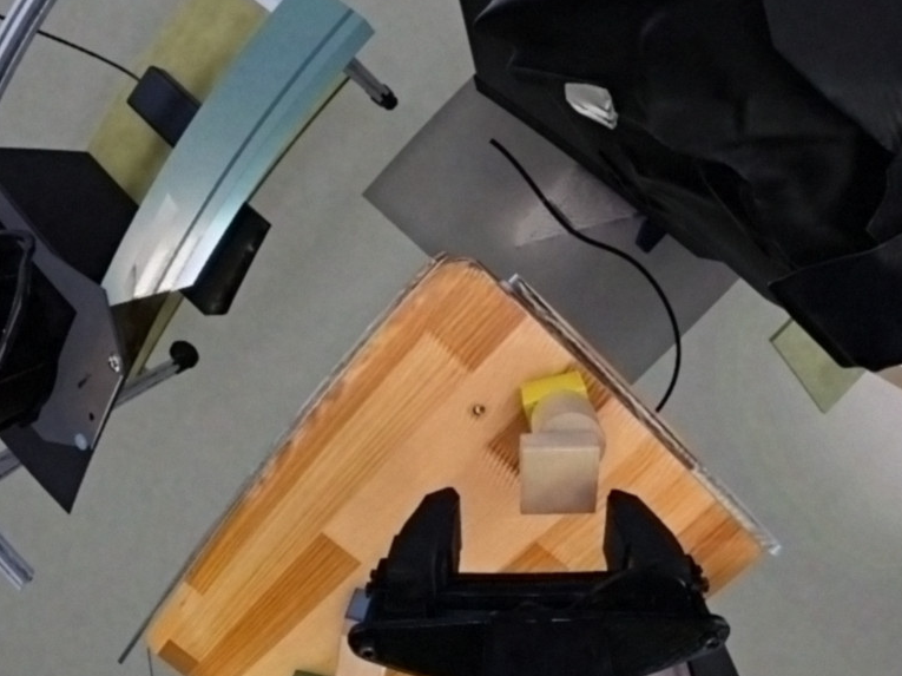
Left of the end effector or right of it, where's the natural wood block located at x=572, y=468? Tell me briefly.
Looks like right.
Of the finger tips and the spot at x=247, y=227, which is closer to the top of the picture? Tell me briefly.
The spot at x=247, y=227 is closer to the top edge than the finger tips.
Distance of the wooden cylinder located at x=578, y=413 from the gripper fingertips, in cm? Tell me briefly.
Distance is 5 centimeters.
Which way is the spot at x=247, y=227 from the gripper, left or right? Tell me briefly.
Going by the photo, left.
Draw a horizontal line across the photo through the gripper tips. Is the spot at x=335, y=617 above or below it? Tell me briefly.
The spot at x=335, y=617 appears below the gripper tips in the photo.
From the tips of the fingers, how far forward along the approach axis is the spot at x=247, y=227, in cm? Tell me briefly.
Around 10 centimeters forward.
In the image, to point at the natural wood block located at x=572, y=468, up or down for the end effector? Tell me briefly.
The gripper should go up.
